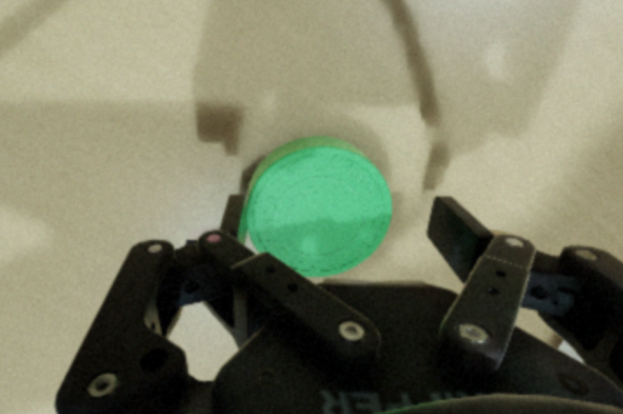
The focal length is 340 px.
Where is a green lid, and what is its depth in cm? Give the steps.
Position in the image: (305, 204)
Edges: (255, 171), (382, 239)
Span in pixels = sqrt((382 - 255)**2 + (239 - 171)**2) = 144 px
Real span ~ 7.0 cm
Depth = focal length * real span / span in pixels = 340 * 7.0 / 144 = 16.5 cm
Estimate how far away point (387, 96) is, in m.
0.155
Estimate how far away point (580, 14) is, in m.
0.142
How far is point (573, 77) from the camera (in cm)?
15.2
